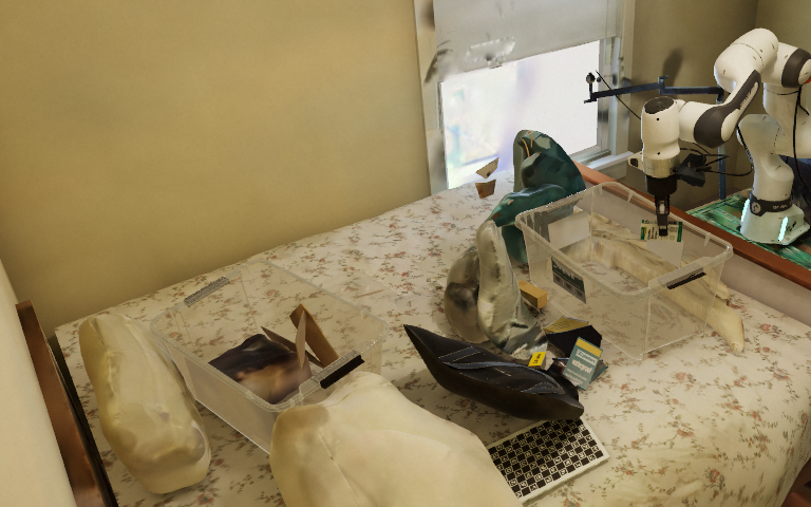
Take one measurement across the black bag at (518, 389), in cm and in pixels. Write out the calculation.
Physical size ≈ 42.3 cm
Edges: (419, 354), (583, 412)
Apparent size = sqrt((583 - 419)^2 + (412 - 354)^2) = 174 px
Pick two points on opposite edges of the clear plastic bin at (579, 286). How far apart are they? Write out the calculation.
Physical size ≈ 62.7 cm
Edges: (520, 213), (709, 316)
Apparent size = sqrt((709 - 520)^2 + (316 - 213)^2) = 215 px
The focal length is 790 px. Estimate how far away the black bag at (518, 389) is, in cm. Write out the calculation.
Distance = focal length * physical size / apparent size = 790 * 42.3 / 174 = 192.1 cm
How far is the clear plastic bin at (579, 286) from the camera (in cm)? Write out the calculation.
Distance = focal length * physical size / apparent size = 790 * 62.7 / 215 = 230.4 cm
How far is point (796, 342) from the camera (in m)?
2.192
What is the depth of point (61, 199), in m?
2.570
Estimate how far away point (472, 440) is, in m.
1.818
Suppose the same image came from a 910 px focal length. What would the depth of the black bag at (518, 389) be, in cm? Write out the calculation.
Distance = focal length * physical size / apparent size = 910 * 42.3 / 174 = 221.2 cm
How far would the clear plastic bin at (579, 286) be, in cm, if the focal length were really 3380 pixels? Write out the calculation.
Distance = focal length * physical size / apparent size = 3380 * 62.7 / 215 = 985.7 cm
